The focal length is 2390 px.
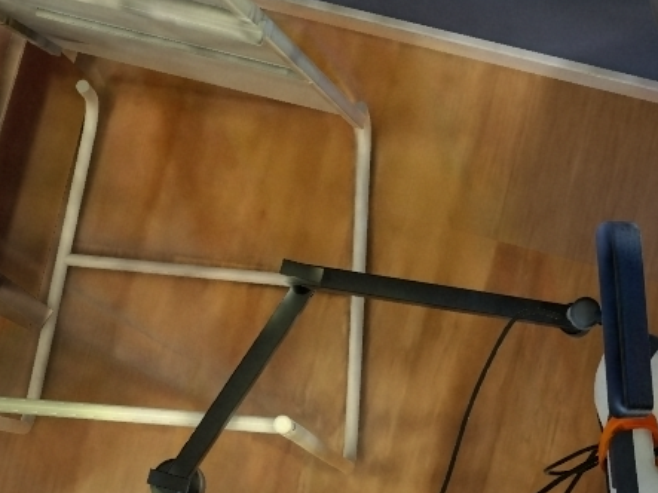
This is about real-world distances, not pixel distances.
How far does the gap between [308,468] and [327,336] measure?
0.600ft

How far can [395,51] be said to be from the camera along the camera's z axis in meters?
3.349

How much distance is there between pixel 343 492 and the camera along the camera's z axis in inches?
128.63

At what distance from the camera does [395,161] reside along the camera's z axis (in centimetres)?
332.7

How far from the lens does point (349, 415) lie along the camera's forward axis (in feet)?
10.723

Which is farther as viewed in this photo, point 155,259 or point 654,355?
point 155,259

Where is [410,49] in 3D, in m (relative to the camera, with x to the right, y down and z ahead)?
(0.114, -0.276, 3.348)

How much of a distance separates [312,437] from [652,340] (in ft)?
1.462

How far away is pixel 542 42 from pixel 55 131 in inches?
27.57

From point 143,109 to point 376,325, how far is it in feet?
1.474

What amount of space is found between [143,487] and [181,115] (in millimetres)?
522

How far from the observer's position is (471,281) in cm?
329.6

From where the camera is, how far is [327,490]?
3269mm

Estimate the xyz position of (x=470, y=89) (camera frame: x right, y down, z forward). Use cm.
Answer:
(19.7, -21.9, 333.5)

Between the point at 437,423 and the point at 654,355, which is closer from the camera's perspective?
the point at 654,355

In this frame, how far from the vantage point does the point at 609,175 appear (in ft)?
10.843

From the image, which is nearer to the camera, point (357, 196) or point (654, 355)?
point (654, 355)

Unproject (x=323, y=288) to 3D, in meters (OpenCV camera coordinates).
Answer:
(-0.006, 0.039, 2.233)

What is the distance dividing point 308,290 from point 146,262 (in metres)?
1.094

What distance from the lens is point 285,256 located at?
10.886 ft

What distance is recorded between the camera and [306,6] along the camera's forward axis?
3.285 metres
